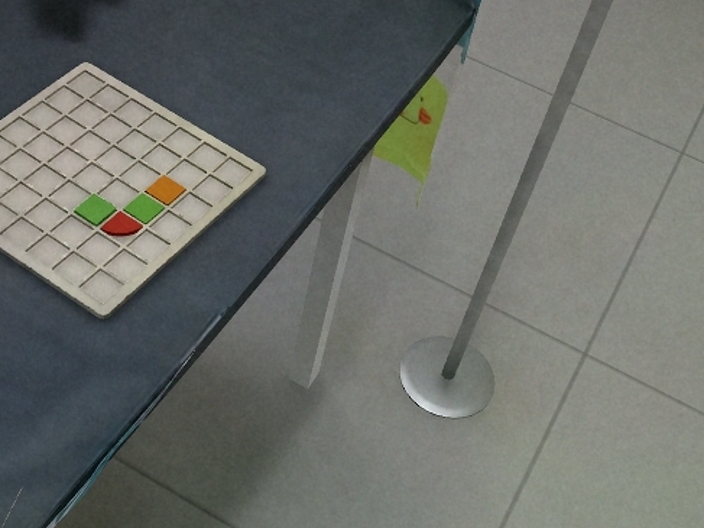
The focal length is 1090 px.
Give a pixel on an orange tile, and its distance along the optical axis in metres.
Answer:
(168, 187), 0.977 metres

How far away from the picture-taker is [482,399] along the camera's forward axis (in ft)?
5.86

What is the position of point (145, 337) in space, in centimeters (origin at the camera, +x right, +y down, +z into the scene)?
(-16.9, 6.0, 88.1)

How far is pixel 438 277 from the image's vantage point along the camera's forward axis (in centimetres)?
195.2

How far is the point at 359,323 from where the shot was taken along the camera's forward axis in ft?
6.09

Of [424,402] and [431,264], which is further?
[431,264]

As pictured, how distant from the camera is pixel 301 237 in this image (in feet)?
6.42

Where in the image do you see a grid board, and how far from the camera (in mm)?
(35, 178), 965 mm

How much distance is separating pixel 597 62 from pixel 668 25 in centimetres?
25.3

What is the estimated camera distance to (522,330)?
6.251 feet

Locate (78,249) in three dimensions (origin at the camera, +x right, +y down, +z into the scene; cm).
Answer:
(-23.4, -1.2, 92.2)

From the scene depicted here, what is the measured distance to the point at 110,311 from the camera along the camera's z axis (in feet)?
2.90

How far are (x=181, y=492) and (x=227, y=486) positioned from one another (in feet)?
0.23

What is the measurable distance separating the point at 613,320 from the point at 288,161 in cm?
107.5

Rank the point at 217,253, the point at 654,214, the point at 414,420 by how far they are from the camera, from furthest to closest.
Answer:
the point at 654,214 > the point at 414,420 > the point at 217,253

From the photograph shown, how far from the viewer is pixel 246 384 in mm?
1744

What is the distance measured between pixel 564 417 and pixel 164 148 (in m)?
1.01

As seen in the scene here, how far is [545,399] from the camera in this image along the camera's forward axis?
5.973ft

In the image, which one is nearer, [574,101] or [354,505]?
[354,505]
